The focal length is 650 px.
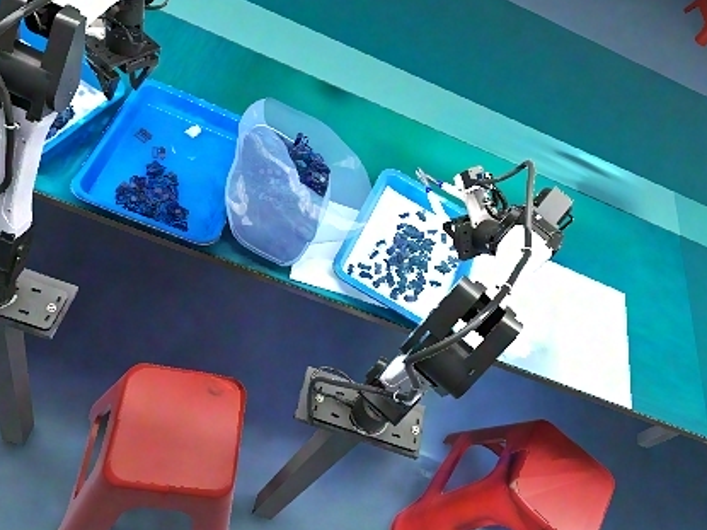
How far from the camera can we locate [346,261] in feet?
4.159

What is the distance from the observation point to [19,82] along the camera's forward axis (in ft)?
2.556

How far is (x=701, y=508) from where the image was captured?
2.175 meters

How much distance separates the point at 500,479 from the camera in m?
1.514

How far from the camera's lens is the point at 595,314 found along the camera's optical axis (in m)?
1.443

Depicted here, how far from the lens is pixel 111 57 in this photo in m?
1.024

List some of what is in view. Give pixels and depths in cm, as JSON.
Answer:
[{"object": "translucent container", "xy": [259, 190], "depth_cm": 117.0}, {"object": "white liner", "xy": [389, 201], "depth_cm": 139.2}, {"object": "flat rectangular sheet", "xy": [576, 324], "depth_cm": 140.7}, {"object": "blue tray", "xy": [203, 193], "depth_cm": 124.2}, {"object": "red stool", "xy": [559, 506], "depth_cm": 148.4}]

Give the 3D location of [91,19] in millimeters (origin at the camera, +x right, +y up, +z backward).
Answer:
(-335, 314, -833)

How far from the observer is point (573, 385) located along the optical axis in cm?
131.6

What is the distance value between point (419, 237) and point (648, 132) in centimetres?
99.2

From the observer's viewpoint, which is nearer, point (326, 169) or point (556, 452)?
point (326, 169)

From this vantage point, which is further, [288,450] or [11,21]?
[288,450]

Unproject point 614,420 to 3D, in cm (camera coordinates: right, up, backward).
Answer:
(89.9, -53.3, -224.1)

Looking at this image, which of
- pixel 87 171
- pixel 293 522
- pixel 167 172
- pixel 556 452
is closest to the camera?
pixel 87 171

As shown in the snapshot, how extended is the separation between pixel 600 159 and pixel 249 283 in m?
1.085

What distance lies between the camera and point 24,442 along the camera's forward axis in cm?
156.6

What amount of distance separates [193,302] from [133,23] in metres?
1.055

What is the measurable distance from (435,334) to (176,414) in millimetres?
730
